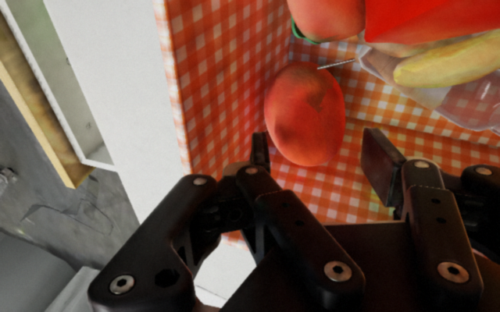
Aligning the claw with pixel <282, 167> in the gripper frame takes 1.2 centimetres left and 2.6 centimetres down.
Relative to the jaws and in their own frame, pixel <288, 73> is 1.2 centimetres left, 3.2 centimetres up and 1.8 centimetres forward.
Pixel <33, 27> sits 36.9 centimetres from the gripper's fingertips.
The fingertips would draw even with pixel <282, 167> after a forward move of 2.6 centimetres.
